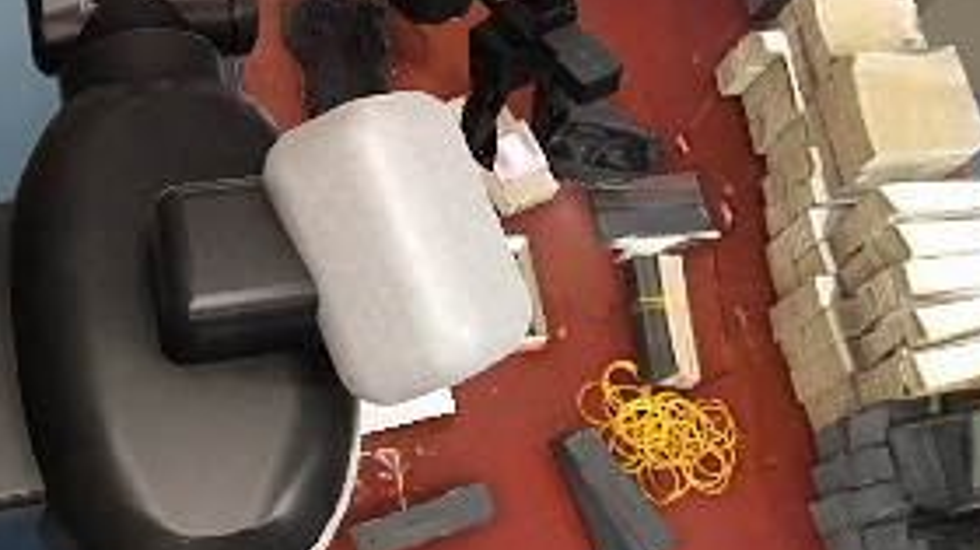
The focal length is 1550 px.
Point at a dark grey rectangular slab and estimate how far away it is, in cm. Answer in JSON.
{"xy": [680, 211], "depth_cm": 160.1}
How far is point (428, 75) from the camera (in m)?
1.636
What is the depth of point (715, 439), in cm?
151.8
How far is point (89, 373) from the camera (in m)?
0.831
